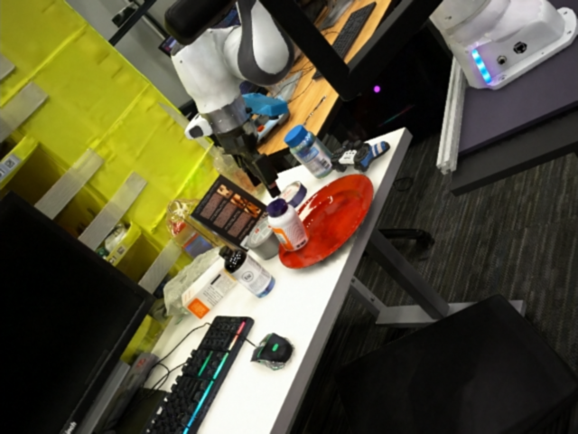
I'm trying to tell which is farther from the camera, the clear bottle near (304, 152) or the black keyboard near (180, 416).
clear bottle
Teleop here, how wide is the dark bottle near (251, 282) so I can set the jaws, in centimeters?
6
